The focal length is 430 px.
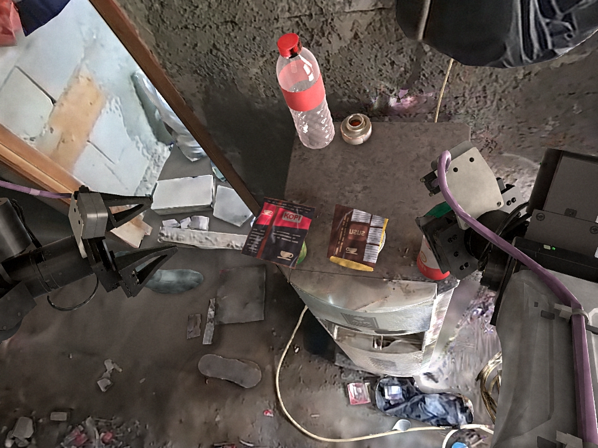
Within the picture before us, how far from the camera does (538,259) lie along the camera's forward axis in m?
0.31

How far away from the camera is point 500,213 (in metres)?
0.44

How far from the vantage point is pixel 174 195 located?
2200 mm

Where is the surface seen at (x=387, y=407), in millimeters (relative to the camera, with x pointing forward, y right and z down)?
(1558, 318, 660)

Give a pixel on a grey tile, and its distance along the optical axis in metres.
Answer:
(240, 291), 1.910 metres

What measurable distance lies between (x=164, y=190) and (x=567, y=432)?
2.22m

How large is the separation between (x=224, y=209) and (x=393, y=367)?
3.815 feet

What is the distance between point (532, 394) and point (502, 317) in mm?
108

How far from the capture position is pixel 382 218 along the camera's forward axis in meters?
0.60

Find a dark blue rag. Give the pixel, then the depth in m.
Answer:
(444,413), 1.500 m

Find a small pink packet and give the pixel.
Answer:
(359, 391)

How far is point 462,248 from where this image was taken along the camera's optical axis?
462mm

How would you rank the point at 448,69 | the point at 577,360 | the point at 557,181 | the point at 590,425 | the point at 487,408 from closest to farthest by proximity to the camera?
the point at 590,425
the point at 577,360
the point at 557,181
the point at 448,69
the point at 487,408

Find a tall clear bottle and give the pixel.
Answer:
(308, 121)

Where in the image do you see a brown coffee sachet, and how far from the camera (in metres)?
(352, 233), 0.599 metres

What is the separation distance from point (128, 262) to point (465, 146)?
1.337ft

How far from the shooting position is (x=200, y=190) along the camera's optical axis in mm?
2186

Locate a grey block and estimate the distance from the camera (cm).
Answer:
[193, 200], 216.4 cm

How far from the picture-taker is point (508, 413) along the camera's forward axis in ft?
0.61

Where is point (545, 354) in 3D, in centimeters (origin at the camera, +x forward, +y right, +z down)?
(21.4, 12.1, 6.4)

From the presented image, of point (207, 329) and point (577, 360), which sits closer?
point (577, 360)

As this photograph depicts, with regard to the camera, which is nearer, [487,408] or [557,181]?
[557,181]

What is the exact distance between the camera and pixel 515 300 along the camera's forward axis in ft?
0.90
